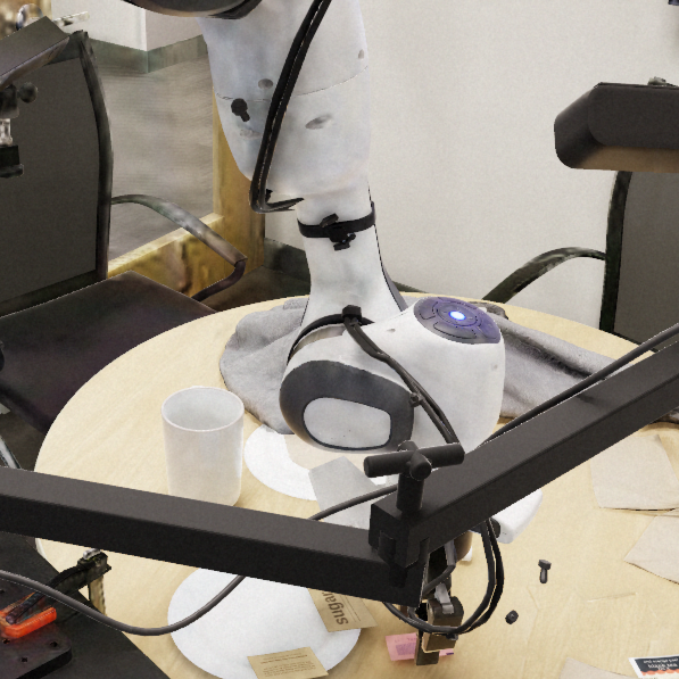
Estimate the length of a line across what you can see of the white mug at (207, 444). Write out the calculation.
Actual size ≈ 8.4 cm
Edge pixels: (163, 443), (241, 446)
Size in the image = √((241 - 163)² + (446 - 443)²) = 78 px
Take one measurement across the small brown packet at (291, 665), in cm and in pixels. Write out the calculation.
Actual size ≈ 6.2 cm
Edge pixels: (253, 671), (319, 661)
Size in the image = √((319 - 253)² + (671 - 661)²) = 67 px
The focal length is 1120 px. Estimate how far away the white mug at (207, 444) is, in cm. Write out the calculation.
Distance from the camera = focal length × actual size / size in the image = 1120 × 8.4 / 78 = 120.6 cm
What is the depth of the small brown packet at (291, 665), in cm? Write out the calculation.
Distance from the camera = focal length × actual size / size in the image = 1120 × 6.2 / 67 = 103.6 cm
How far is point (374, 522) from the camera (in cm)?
44.5
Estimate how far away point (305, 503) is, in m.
1.267
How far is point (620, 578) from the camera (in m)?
1.170
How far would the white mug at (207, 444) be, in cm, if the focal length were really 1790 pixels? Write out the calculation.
Distance from the camera = focal length × actual size / size in the image = 1790 × 8.4 / 78 = 192.8 cm
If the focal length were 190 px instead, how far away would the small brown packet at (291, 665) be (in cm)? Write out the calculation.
Distance from the camera = focal length × actual size / size in the image = 190 × 6.2 / 67 = 17.6 cm
